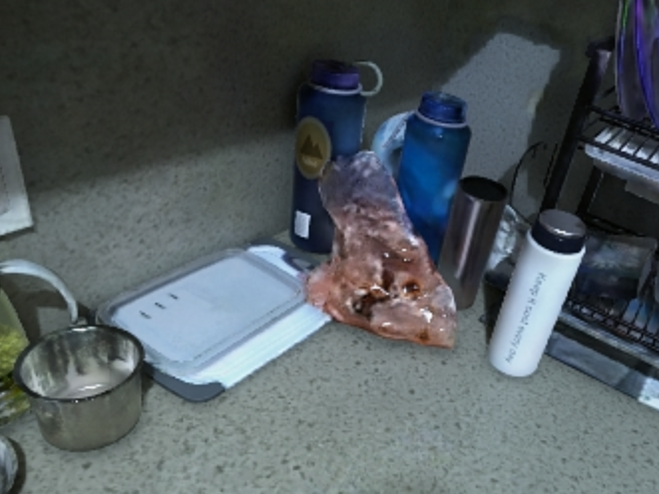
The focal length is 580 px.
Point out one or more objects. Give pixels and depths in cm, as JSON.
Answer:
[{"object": "steel tumbler", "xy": [466, 265], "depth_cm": 79.7}, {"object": "reddish plastic bag", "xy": [385, 299], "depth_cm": 77.0}, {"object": "rectangular plastic container", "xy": [245, 283], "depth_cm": 83.6}]

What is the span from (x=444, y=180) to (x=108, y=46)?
0.42 metres

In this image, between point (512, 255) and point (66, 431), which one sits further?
point (512, 255)

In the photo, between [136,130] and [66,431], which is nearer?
[66,431]

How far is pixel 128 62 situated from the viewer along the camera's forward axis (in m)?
0.67

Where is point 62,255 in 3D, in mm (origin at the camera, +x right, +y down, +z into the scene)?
(-282, 15, 709)

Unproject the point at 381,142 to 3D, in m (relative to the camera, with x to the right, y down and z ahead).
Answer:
(0.094, -0.170, 0.979)

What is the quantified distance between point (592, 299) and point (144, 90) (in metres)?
0.65

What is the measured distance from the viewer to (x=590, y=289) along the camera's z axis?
751 millimetres

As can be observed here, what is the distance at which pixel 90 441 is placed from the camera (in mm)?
593

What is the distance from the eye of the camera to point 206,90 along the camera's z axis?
0.76 m

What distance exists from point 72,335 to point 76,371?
0.05 metres

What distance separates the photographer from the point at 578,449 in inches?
24.88

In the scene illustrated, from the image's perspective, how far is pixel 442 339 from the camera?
2.457 ft

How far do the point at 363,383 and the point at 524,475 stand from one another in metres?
0.22

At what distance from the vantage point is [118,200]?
73.1 cm

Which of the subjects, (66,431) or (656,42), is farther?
(656,42)

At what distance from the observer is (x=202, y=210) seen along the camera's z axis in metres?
0.83
